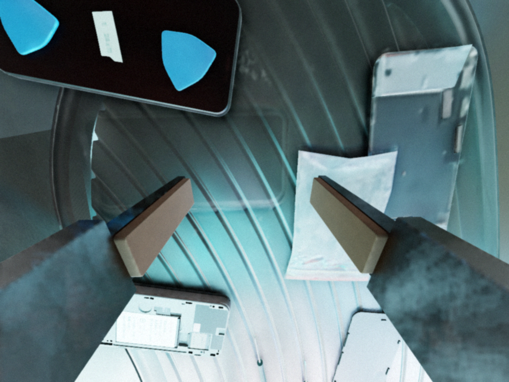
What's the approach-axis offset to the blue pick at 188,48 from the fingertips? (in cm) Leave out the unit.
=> 4.0
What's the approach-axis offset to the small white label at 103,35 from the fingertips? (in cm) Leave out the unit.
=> 4.1
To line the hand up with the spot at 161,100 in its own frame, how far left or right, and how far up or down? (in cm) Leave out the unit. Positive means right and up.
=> -5.7, 4.6
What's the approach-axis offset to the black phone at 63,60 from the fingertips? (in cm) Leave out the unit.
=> 4.0
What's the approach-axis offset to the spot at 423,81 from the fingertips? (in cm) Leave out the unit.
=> 4.3
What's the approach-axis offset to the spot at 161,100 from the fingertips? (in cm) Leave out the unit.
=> 3.6
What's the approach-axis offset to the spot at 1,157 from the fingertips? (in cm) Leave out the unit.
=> 3.6
